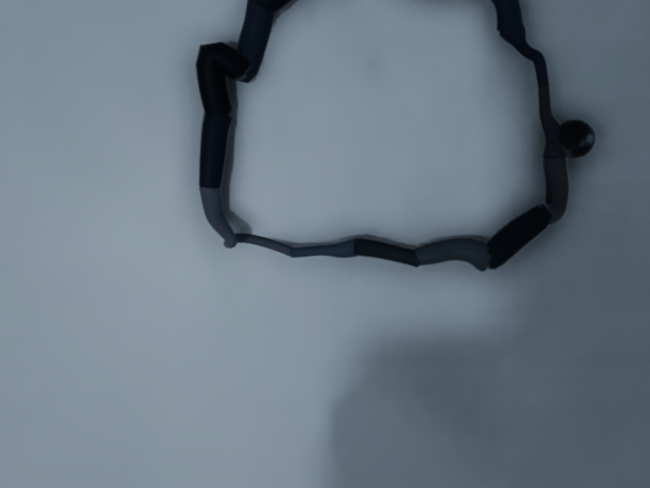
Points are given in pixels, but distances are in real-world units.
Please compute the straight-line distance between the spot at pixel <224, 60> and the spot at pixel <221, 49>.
0.2 cm

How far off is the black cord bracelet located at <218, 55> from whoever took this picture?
12.4 cm

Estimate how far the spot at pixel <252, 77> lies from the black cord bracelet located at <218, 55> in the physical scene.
0.9 cm

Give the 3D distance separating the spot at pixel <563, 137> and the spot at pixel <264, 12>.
6.7 cm

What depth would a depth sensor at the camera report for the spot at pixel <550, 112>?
12.7 cm

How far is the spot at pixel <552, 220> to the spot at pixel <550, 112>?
2.3 cm

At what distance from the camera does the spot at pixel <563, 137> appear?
12.7 cm

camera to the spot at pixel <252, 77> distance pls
12.9 cm

